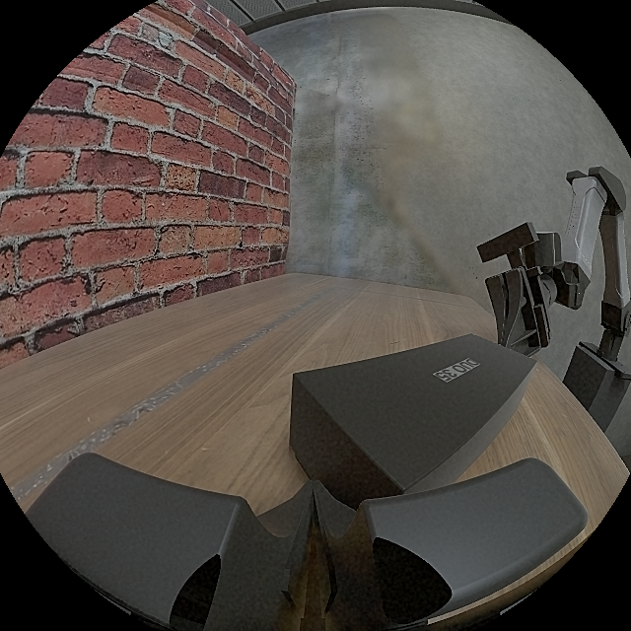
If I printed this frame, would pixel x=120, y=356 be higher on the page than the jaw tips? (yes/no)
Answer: Yes.
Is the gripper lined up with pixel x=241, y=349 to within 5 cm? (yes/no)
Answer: no
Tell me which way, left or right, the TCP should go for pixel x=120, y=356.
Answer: Hmm, left.
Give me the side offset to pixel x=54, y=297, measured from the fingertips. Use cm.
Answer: Around 40.7 cm to the left.
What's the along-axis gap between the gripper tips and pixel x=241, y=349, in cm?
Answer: Roughly 20.0 cm.
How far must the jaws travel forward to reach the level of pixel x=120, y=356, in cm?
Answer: Approx. 14.0 cm.
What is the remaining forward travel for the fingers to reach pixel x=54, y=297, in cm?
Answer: Still 14.3 cm.
